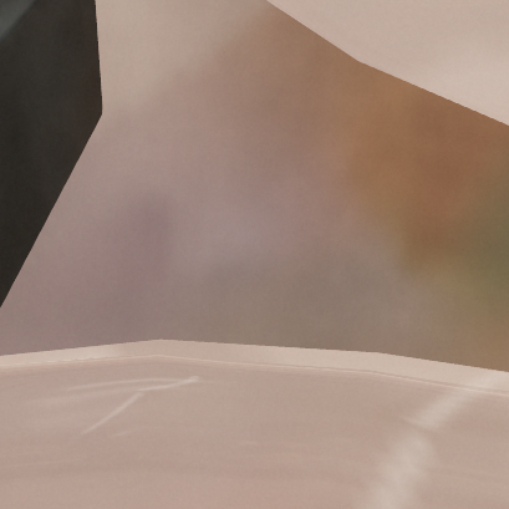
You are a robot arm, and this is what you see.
**Horizontal alignment with point (235, 0) requires moving which way, left or right? Answer in a sentence.**
To reach point (235, 0), the hand has to go left.

**how far do my fingers have to go to hit point (312, 239), each way
Answer in a sentence.**
The fingertips will meet point (312, 239) after a gripper-frame move of 0.3 cm to the left, 4.6 cm down and 3.3 cm forward.

**Find the distance between point (235, 0) and the camera. Answer in a sentence.**
The depth of point (235, 0) is 16.3 cm.

